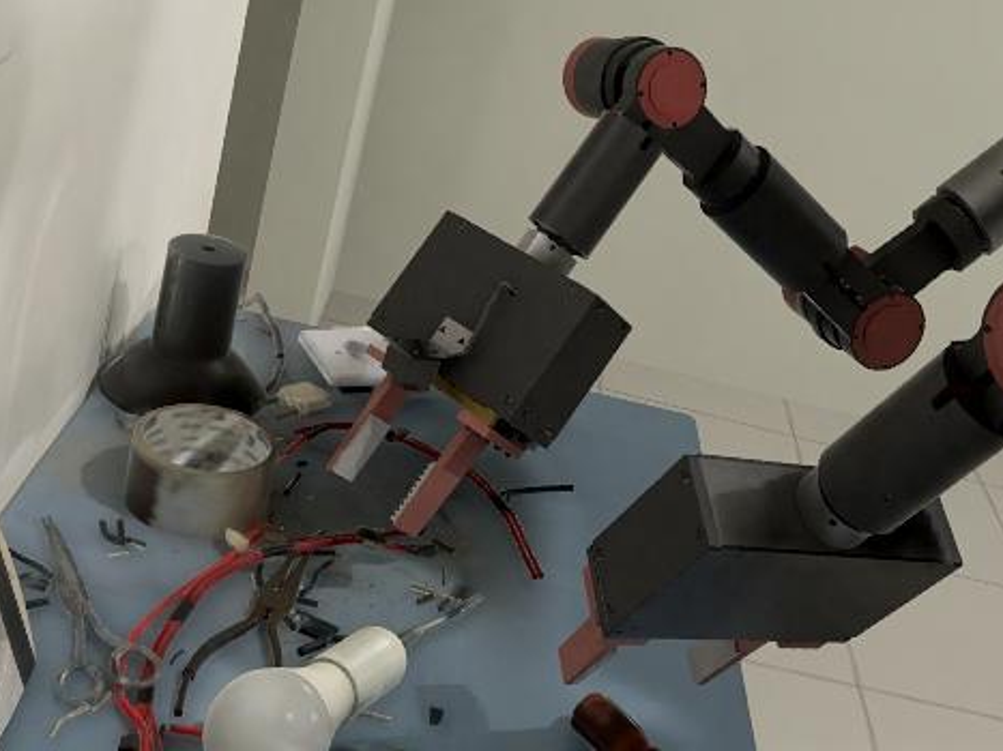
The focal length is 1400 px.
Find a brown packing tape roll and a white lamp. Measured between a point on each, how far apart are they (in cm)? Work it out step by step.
Brown packing tape roll: at (248, 443), depth ≈ 89.1 cm
White lamp: at (376, 672), depth ≈ 71.9 cm
Gap in the image plane ≈ 15.4 cm
Depth gap = 89.1 − 71.9 = 17.2 cm
Straight-line distance = √(gap in the image plane² + depth gap²) = √(15.4² + 17.2²) = 23.1 cm
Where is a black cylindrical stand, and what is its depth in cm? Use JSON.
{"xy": [198, 340], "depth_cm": 95.2}
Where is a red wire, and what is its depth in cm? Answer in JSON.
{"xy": [527, 554], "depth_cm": 90.4}
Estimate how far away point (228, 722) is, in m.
0.637
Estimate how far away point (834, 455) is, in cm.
57.2
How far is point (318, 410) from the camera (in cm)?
100.3
